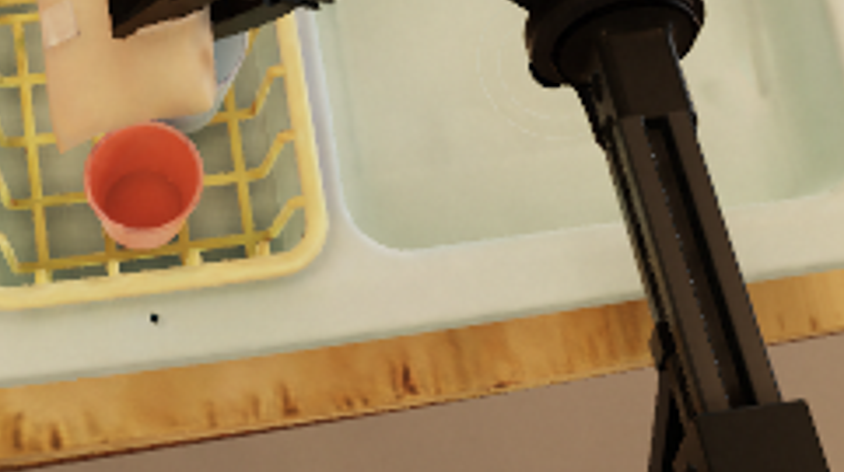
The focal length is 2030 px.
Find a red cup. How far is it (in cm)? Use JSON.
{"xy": [148, 180], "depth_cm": 78.4}
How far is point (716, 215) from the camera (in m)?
0.511
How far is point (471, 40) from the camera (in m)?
0.839
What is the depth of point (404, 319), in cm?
73.4
